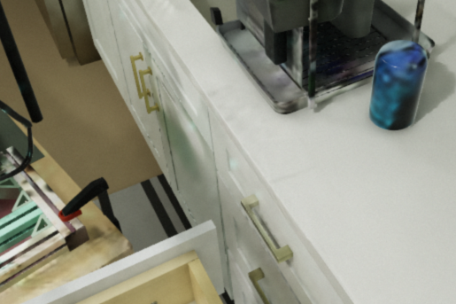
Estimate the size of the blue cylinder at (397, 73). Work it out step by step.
Physical span ≈ 15.3 cm
Opposite edges: (385, 129), (406, 39)
Span in the image = sqrt((406 - 385)^2 + (129 - 39)^2) = 92 px
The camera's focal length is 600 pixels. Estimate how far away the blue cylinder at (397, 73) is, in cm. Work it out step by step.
Depth = focal length * physical span / span in the image = 600 * 15.3 / 92 = 99.8 cm
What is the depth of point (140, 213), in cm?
199.9
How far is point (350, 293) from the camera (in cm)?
77.7
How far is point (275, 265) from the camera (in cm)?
110.1
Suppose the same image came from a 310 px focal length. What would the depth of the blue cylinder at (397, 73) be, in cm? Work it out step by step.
Depth = focal length * physical span / span in the image = 310 * 15.3 / 92 = 51.6 cm
